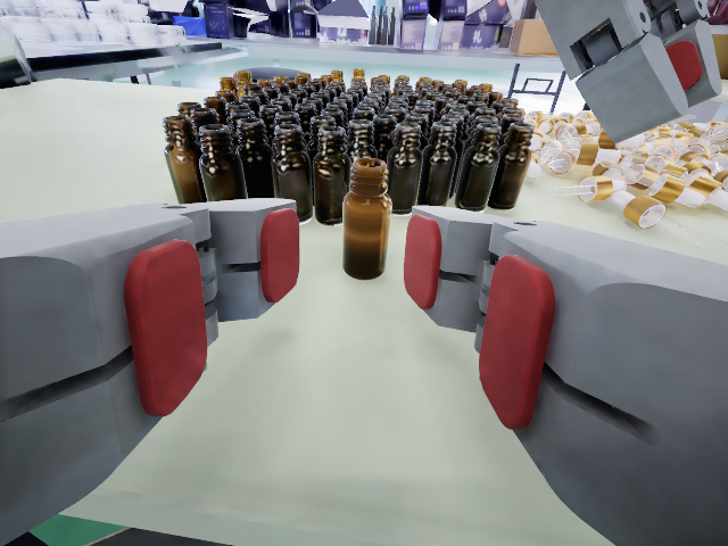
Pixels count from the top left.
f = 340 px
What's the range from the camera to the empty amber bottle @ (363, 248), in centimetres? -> It's about 16.6 cm away.
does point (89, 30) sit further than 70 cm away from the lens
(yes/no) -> Yes
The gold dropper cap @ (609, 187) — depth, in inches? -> I'd say 10.5 in.
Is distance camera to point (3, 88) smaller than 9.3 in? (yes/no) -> No
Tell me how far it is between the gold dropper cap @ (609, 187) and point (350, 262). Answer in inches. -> 8.9 in or so.
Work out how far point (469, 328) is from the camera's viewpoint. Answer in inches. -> The camera is 4.2 in from point (469, 328).
